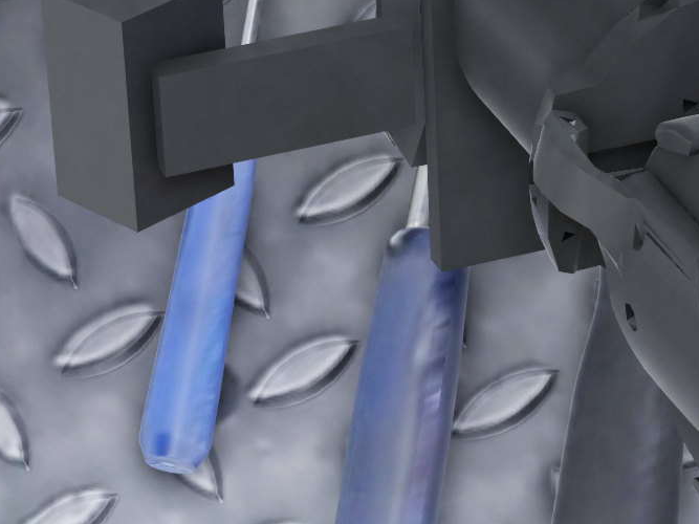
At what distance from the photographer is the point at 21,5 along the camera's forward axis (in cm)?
108.4

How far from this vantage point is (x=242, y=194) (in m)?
1.037

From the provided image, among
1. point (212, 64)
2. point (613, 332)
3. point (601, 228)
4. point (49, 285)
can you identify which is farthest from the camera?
point (49, 285)

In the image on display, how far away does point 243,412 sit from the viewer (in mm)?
1033

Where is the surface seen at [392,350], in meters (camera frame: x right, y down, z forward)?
(0.010, 0.020, 1.002)

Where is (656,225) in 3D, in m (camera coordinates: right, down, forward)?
(0.050, -0.006, 0.716)

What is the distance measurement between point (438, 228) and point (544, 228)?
0.251 ft

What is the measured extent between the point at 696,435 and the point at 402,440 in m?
0.264

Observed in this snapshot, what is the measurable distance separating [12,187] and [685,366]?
384 mm

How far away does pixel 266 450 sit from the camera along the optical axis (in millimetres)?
1028

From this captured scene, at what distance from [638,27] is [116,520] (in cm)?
30.9

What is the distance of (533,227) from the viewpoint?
84.4cm

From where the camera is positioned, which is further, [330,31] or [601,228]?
[330,31]

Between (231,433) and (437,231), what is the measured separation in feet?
0.667

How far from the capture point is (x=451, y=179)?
83.3 centimetres

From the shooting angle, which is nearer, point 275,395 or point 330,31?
point 330,31

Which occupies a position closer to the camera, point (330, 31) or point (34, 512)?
point (330, 31)

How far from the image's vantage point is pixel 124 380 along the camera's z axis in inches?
41.03

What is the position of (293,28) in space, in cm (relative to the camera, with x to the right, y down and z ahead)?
(-1.3, -5.6, 106.4)

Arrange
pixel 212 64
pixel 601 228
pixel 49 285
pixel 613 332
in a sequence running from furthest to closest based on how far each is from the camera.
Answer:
1. pixel 49 285
2. pixel 613 332
3. pixel 212 64
4. pixel 601 228

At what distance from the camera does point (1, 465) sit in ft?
3.417

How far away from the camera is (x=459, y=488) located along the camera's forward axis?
3.325 ft

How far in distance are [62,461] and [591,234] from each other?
296 millimetres
